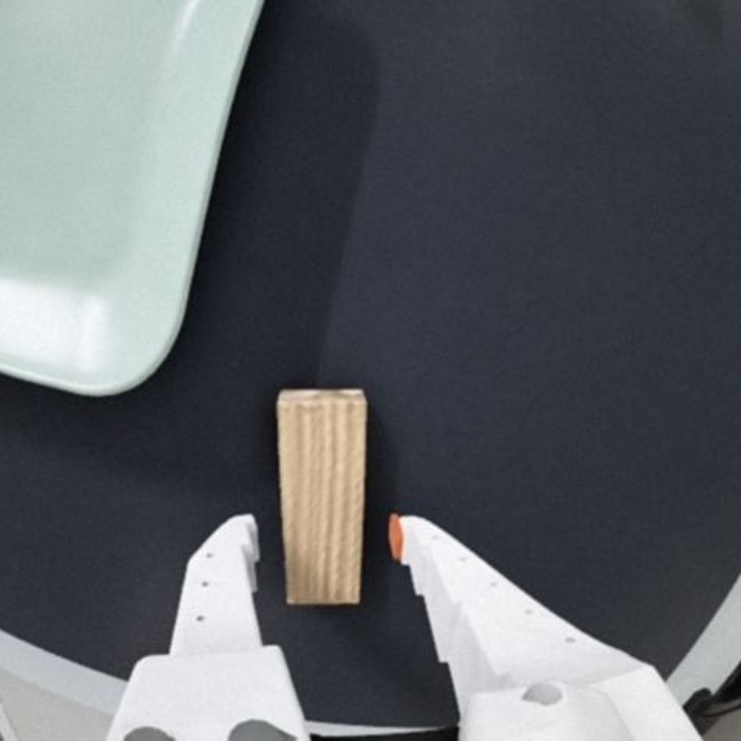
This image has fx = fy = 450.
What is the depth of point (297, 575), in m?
0.118
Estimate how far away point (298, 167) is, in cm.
10.3
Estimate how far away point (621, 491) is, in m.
0.125
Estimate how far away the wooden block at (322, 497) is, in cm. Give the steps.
Actual size ≈ 2.1 cm
Endpoints: (280, 497), (363, 497)
Apparent size = 363 − 280 = 83 px
Distance = focal length × actual size ÷ apparent size = 450 × 2.1 ÷ 83 = 11.4 cm
